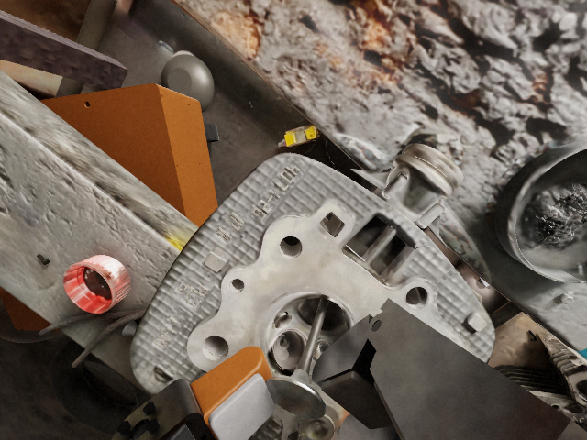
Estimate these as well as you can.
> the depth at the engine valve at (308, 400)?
0.096 metres, roughly.
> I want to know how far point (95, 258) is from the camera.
Around 0.211 metres.
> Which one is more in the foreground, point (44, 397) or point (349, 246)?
Point (349, 246), I think.
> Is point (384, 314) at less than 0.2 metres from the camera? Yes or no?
yes
